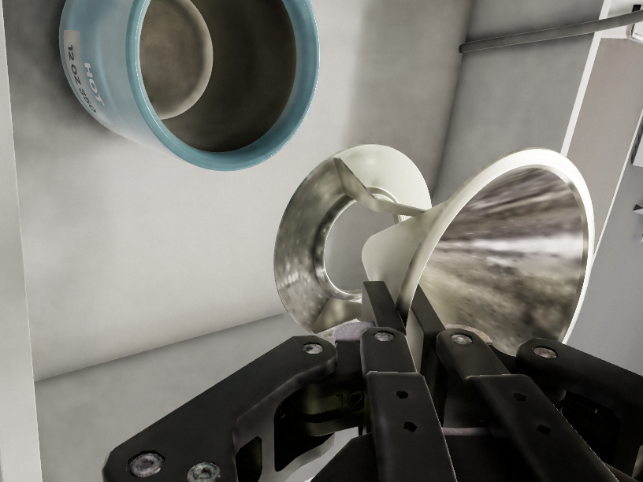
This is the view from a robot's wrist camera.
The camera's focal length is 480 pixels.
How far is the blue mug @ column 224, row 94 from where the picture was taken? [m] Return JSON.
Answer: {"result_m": 0.236}
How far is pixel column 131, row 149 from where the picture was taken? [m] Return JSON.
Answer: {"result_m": 0.244}
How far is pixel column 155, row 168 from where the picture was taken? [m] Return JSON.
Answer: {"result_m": 0.256}
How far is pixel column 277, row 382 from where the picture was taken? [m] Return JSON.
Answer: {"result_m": 0.103}
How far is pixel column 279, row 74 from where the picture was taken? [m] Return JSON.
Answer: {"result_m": 0.211}
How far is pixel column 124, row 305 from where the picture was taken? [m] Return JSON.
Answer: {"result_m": 0.270}
